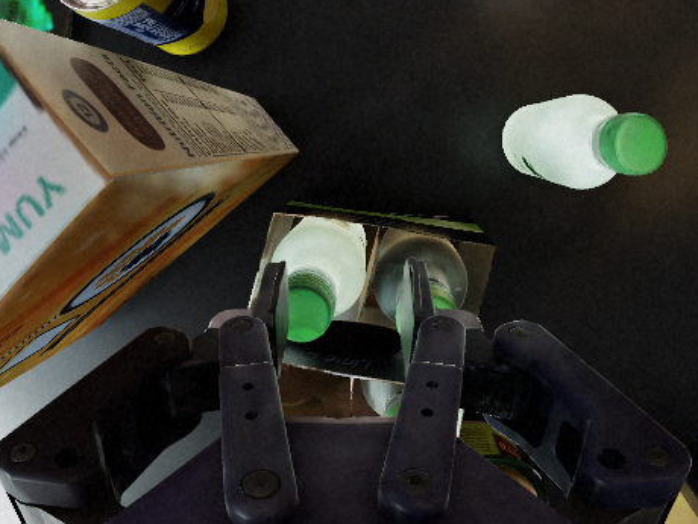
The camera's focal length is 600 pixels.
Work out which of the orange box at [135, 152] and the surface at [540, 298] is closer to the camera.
The orange box at [135, 152].
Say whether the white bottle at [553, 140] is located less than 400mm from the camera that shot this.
Yes.
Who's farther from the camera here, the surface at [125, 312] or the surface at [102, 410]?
The surface at [125, 312].
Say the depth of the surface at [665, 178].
380mm.
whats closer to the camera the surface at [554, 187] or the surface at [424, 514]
The surface at [424, 514].
